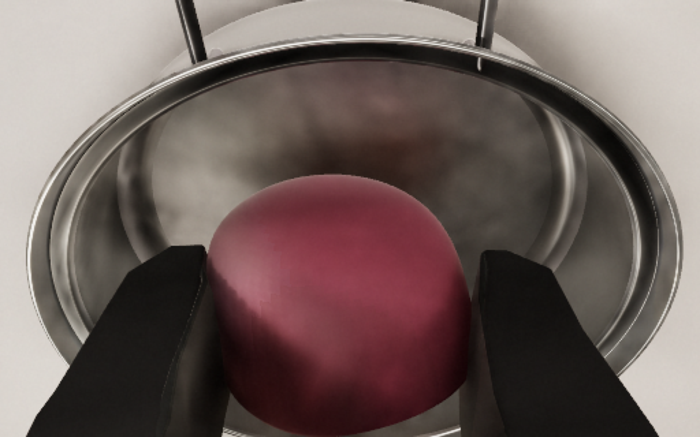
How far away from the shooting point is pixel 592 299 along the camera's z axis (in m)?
0.111

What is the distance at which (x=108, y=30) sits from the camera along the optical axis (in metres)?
0.097

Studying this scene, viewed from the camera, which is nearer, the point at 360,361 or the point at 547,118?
the point at 360,361

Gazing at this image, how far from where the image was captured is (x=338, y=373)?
8.1 centimetres

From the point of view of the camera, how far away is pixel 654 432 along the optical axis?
0.224 ft

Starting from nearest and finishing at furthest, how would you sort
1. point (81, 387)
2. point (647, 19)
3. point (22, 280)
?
1. point (81, 387)
2. point (647, 19)
3. point (22, 280)

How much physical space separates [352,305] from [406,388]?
1.5 cm

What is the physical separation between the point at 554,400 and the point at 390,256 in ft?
0.086

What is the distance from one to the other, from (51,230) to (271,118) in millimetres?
39

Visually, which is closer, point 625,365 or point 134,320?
point 134,320

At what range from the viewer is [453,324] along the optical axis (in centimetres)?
8.8

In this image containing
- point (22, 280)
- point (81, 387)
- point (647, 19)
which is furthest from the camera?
point (22, 280)

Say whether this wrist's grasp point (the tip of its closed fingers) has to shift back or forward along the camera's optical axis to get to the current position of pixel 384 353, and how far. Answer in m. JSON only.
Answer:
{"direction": "back", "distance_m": 0.020}

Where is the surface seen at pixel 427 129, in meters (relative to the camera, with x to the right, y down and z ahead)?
(0.013, -0.015, 0.107)

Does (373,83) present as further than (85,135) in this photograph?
Yes

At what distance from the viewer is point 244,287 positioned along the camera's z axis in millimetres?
83

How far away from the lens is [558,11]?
95mm

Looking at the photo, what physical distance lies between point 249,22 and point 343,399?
5.4 centimetres

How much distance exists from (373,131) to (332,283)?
0.037 m

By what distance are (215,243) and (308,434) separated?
3.0cm

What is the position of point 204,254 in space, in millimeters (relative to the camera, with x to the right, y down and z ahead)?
(-21, 5, 91)

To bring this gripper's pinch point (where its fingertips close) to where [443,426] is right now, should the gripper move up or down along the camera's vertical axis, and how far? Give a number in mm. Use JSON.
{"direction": "down", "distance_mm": 31}

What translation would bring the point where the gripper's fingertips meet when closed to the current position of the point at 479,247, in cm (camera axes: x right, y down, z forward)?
(2.7, -0.6, 2.6)

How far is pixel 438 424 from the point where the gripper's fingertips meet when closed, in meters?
0.047

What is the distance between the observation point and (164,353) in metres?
0.075

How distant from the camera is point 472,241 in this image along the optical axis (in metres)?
0.126

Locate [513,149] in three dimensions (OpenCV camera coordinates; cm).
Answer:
(2.9, -1.2, 11.0)
